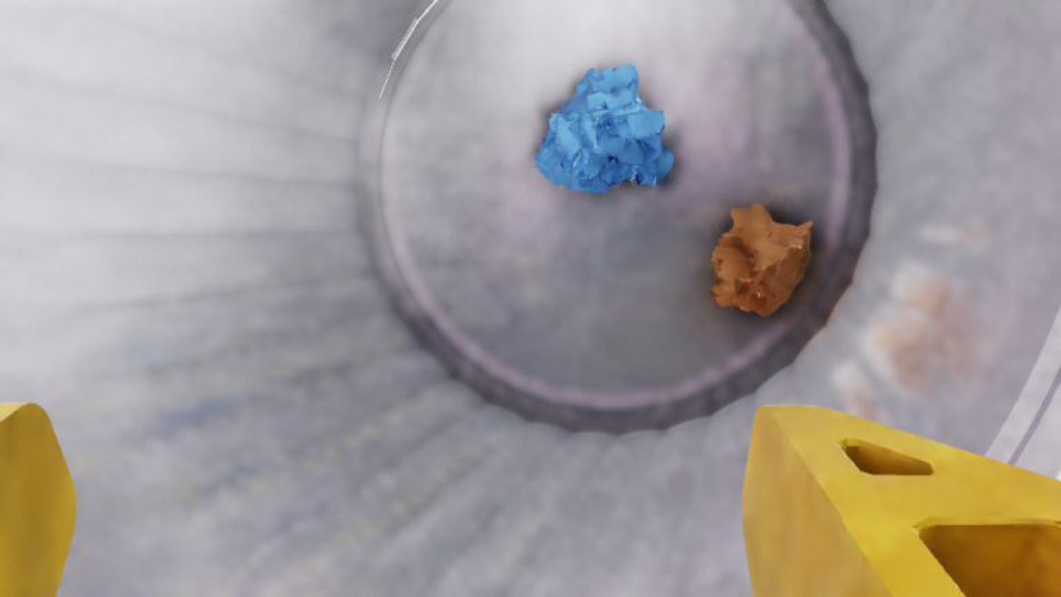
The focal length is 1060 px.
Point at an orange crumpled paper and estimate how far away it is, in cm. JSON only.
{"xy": [752, 264], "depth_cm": 36.1}
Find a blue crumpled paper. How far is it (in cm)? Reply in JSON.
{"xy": [576, 144], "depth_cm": 36.7}
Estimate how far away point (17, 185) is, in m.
0.246
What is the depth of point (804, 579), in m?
0.075
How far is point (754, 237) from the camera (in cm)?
36.3
